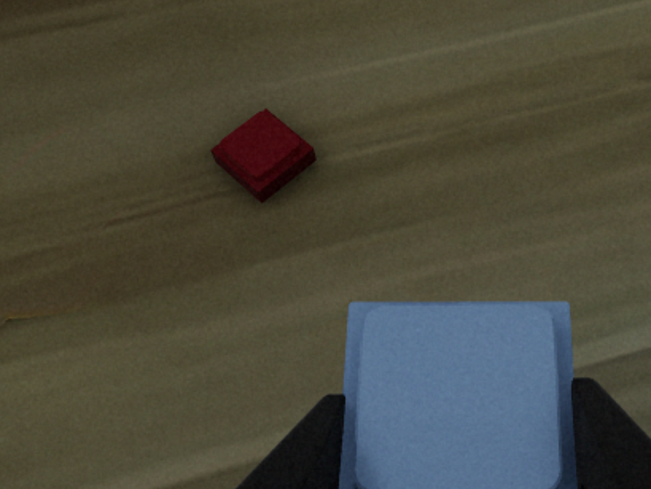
If I'm looking through this camera, how far away is the light blue square brick at x=483, y=408? Measure in cm. 11.5 cm
What depth would a depth sensor at the camera report for the red square flat block at x=255, y=158? Measure in cm. 39.6 cm
Work out how far point x=180, y=386 is from the camera's viewpoint. Measure in cm. 36.3 cm
I'm wondering how far point x=94, y=281 is from the red square flat block at x=255, y=158. Measure in cm. 8.3 cm
Compare the depth of point x=144, y=478 and point x=10, y=129; which is closer to the camera? Point x=144, y=478
Is point x=358, y=110 nearer than 60 cm to the camera or not? (Y/N) Y
What is the true 3D distance from the light blue square brick at x=483, y=408 to point x=144, y=478? Measure in cm. 25.5 cm
Checking: how far is point x=94, y=281 from my camera right now? Measure in cm. 39.2 cm
